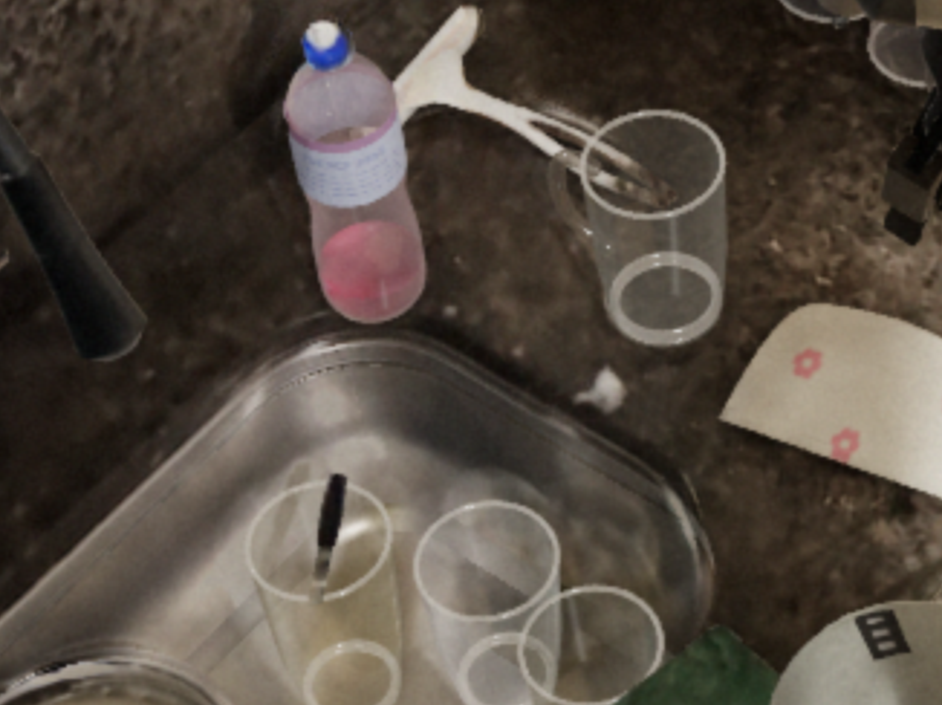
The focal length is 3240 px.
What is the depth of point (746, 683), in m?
1.69
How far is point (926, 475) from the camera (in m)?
1.80
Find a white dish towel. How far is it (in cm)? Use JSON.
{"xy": [853, 382], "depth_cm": 184.1}
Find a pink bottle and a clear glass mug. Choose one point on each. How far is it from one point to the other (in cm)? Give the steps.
Pink bottle: pixel (353, 238), depth ≈ 184.7 cm
Clear glass mug: pixel (651, 247), depth ≈ 181.0 cm
Difference across the image ≈ 17.2 cm
Depth difference = 184.7 − 181.0 = 3.7 cm
Total distance = √(difference across the image² + depth difference²) = √(17.2² + 3.7²) = 17.6 cm
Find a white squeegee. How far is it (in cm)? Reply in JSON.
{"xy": [443, 70], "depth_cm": 201.3}
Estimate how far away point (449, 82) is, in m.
2.01
